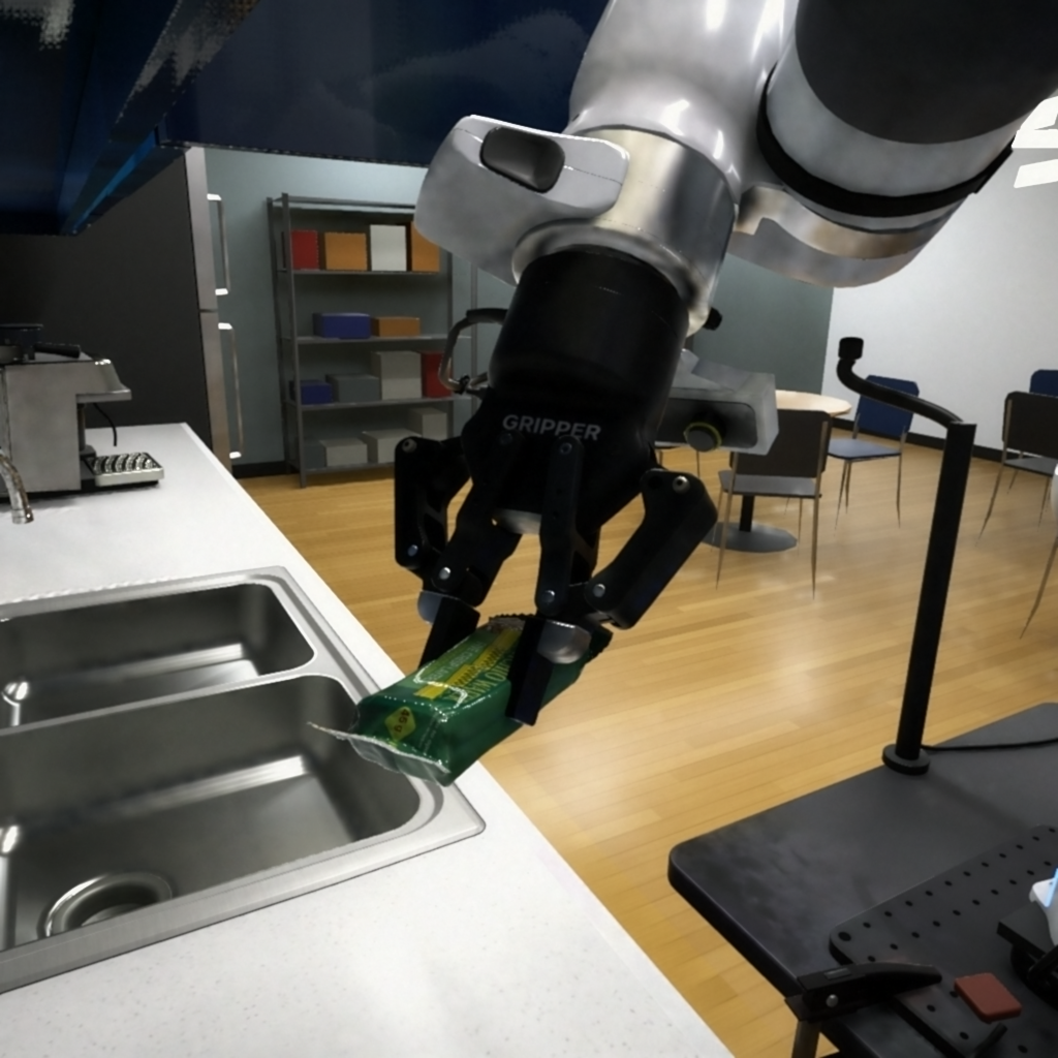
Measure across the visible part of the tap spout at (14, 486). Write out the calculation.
Real size ≈ 8.4 cm
Edges: (7, 456), (24, 523)
Size in pixels = sqrt((24 - 7)^2 + (523 - 456)^2) = 69 px
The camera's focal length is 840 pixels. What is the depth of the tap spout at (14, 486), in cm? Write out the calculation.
Depth = focal length * real size / size in pixels = 840 * 8.4 / 69 = 102.3 cm
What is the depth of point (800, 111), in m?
0.32
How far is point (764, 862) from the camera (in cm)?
76.0
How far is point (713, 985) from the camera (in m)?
1.68
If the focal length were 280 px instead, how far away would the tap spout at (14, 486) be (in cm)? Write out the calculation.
Depth = focal length * real size / size in pixels = 280 * 8.4 / 69 = 34.1 cm
